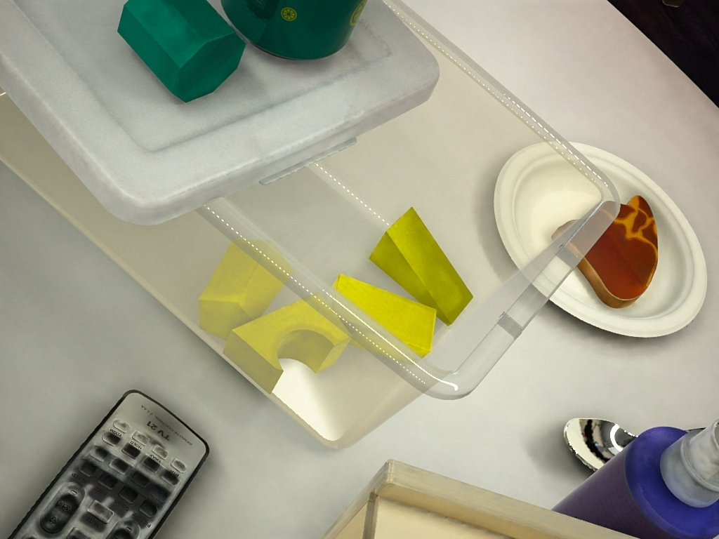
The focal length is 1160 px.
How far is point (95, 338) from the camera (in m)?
0.573
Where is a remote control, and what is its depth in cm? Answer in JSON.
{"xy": [126, 493], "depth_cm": 50.8}
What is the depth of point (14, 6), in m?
0.504
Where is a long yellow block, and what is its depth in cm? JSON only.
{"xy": [420, 259], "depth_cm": 65.7}
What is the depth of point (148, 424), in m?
0.531
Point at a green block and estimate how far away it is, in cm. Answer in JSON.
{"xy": [205, 58], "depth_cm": 48.9}
